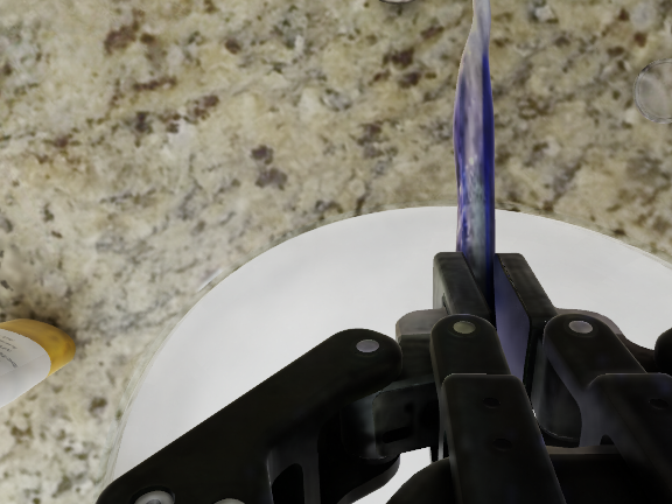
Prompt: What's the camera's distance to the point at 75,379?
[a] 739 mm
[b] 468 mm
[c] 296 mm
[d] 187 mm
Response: [c]

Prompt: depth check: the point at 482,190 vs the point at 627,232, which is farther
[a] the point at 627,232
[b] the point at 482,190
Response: [a]

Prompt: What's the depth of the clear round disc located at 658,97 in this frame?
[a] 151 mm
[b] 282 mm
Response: [b]

